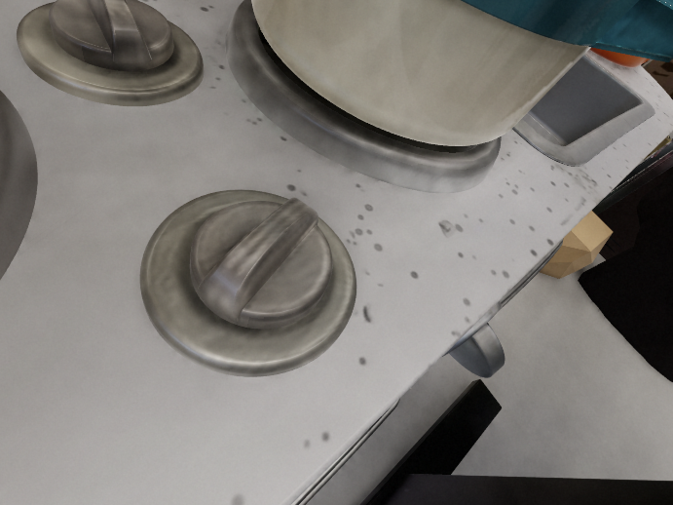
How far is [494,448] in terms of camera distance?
687 millimetres

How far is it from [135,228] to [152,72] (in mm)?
60

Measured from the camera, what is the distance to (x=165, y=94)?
0.352 ft

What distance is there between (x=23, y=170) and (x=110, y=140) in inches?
0.90

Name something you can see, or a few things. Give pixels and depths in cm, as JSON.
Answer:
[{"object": "stove knob", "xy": [139, 33], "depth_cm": 9.8}]

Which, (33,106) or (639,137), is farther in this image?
(639,137)

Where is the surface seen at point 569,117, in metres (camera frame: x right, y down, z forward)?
(0.254, -0.147, 0.354)

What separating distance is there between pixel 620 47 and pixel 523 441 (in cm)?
83.9

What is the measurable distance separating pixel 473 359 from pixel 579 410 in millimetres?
892

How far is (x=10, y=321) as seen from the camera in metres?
0.066

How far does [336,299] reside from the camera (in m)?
0.087

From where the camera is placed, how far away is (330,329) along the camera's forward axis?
0.271 ft

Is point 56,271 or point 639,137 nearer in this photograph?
point 56,271

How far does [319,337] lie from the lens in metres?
0.080

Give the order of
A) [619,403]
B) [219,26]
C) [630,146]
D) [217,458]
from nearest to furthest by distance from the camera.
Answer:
[217,458]
[219,26]
[630,146]
[619,403]

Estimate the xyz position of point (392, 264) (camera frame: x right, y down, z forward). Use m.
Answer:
(0.018, 0.004, 0.106)

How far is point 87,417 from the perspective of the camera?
0.206 feet

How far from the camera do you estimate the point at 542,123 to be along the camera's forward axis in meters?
0.373
